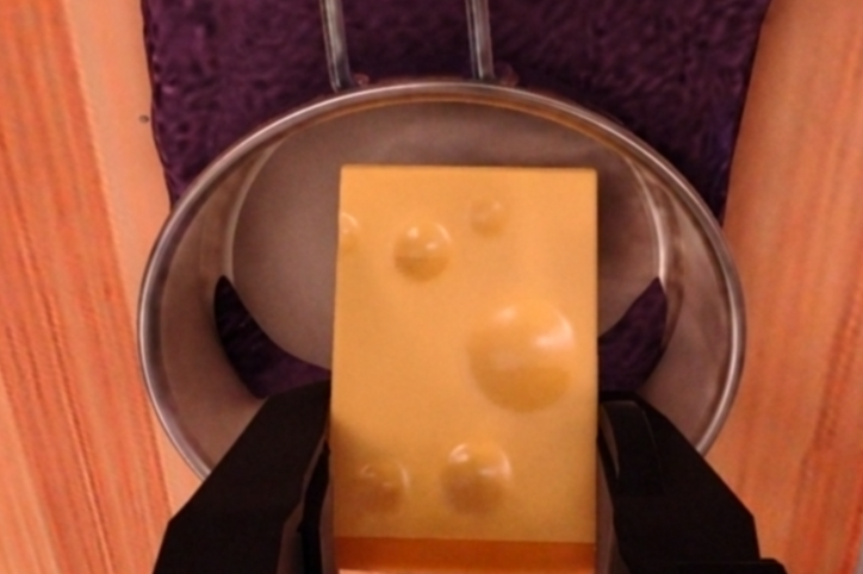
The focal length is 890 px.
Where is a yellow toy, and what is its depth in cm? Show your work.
Pixel: (447, 264)
Edges: (332, 370), (596, 372)
Span in the image = √((596 − 332)² + (372 − 370)²) = 264 px
Real span ≈ 3.8 cm
Depth = focal length × real span / span in the image = 890 × 3.8 / 264 = 12.8 cm
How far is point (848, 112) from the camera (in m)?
0.17
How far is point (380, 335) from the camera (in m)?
0.13
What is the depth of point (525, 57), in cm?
15.0
